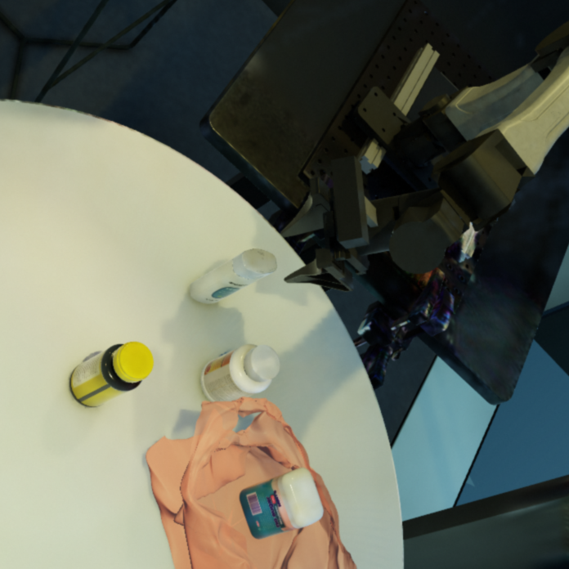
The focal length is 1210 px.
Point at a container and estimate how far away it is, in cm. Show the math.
Pixel: (293, 508)
Edge pixels: (272, 478), (290, 530)
Size in the image = √((290 − 272)² + (530 − 478)²) = 55 px
Physical size ≈ 5.9 cm
Depth = focal length × physical size / size in the image = 1210 × 5.9 / 55 = 129.8 cm
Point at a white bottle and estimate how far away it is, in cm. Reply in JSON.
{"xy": [206, 292], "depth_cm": 141.8}
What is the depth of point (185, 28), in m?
3.08
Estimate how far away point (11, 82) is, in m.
2.69
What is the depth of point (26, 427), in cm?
125.1
